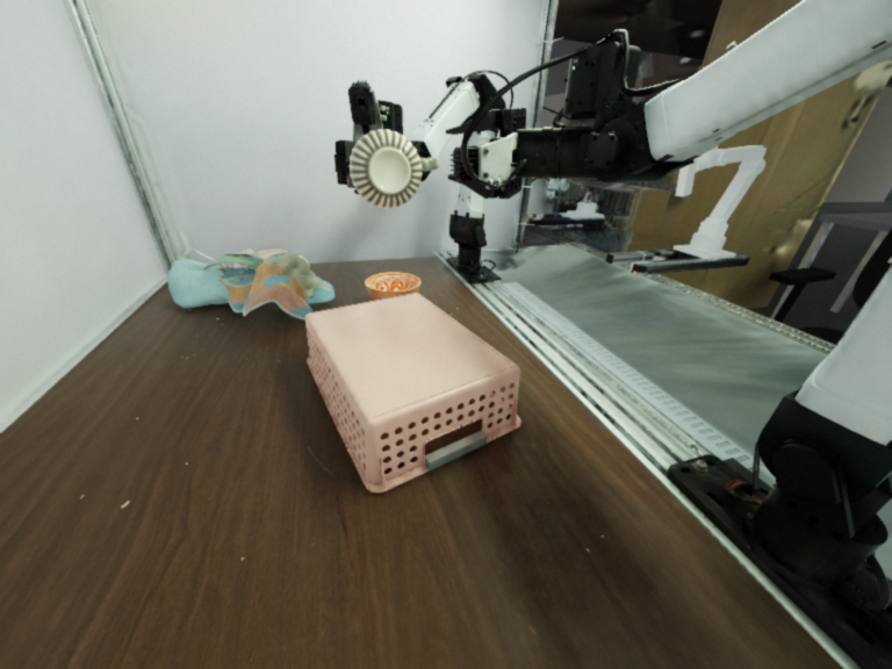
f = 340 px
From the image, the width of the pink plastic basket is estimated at 219 mm.
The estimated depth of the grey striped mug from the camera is 458 mm.
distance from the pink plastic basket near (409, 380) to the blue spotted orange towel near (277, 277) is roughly 392 mm
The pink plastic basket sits 376 mm from the camera.
